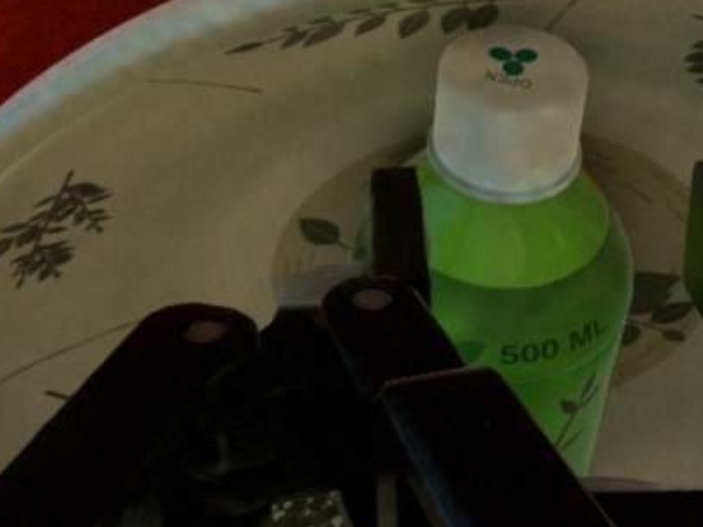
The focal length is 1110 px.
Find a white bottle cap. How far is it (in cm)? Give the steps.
Location: (514, 120)
Edge pixels: (436, 94), (583, 105)
Size in the image = sqrt((583 - 436)**2 + (105 - 94)**2) = 147 px
Real size ~ 2.9 cm
Distance = focal length * real size / size in the image = 1110 * 2.9 / 147 = 21.9 cm
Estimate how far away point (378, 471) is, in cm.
10.8
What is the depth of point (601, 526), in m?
0.084
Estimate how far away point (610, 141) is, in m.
0.278
